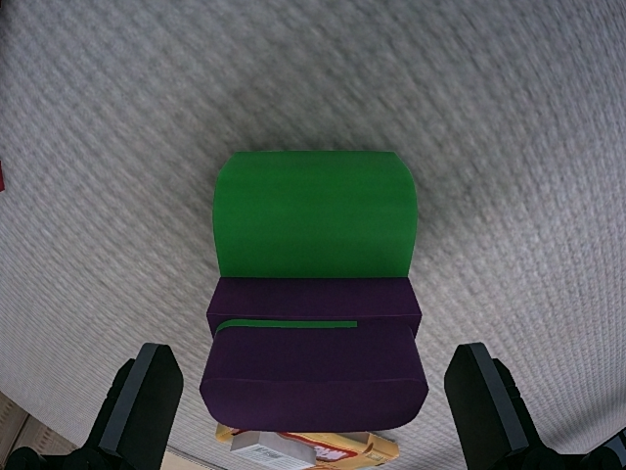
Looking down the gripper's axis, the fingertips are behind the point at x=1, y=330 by 6 cm.
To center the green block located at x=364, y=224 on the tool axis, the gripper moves 2 cm right and 3 cm up.
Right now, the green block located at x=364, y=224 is 4 cm from the gripper tips.
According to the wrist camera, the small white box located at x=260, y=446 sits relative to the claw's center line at 12 cm down.
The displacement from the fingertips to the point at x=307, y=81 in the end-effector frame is 0 cm left, 7 cm up and 6 cm forward.
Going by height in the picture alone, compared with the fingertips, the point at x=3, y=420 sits lower.
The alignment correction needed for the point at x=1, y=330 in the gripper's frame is 29 cm left and 9 cm down.
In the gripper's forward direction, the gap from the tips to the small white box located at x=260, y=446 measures 2 cm.
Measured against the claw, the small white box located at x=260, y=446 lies left.
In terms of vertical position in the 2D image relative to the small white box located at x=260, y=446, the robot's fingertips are further up.
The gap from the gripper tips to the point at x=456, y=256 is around 9 cm.
